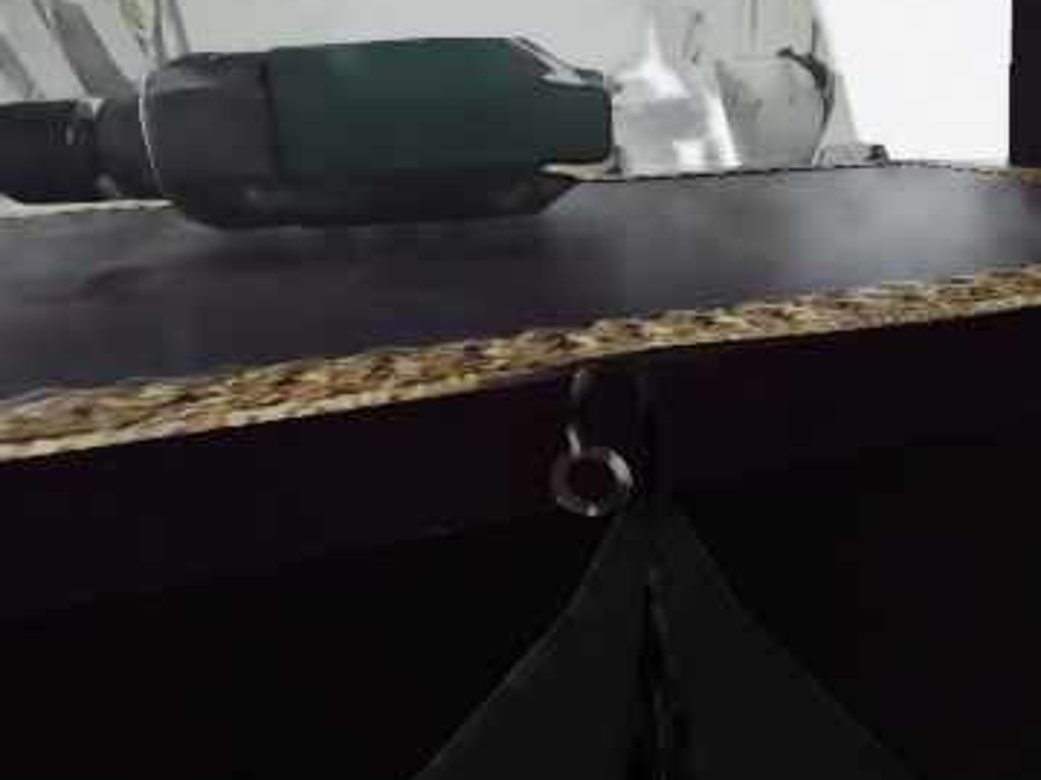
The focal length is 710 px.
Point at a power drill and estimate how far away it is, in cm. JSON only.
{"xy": [337, 129], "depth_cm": 24.8}
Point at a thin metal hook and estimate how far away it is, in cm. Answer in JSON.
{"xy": [601, 363], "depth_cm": 10.1}
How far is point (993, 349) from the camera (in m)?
0.138
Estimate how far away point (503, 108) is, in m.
0.251
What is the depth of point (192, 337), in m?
0.145
